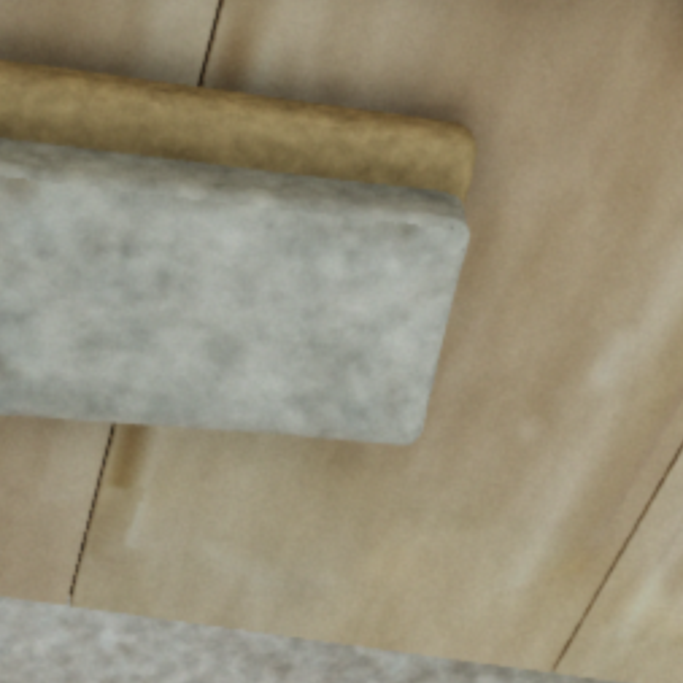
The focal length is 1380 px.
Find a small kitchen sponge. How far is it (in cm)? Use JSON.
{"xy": [49, 206], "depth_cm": 28.3}
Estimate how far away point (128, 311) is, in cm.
30.2
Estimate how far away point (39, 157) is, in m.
0.284
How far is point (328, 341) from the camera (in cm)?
31.5
